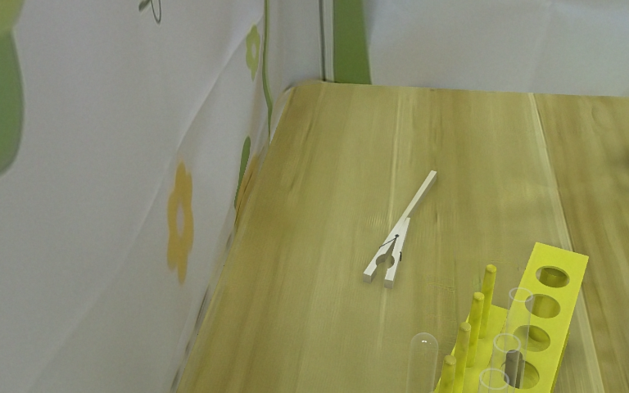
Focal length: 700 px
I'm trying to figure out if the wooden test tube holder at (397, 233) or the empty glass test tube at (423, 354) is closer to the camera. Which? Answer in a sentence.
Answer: That's the empty glass test tube.
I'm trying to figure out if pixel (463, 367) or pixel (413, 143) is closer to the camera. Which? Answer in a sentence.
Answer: That's pixel (463, 367).
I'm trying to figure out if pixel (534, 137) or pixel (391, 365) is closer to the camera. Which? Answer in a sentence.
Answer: That's pixel (391, 365).
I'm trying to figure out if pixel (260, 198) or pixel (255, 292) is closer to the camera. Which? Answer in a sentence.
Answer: That's pixel (255, 292).
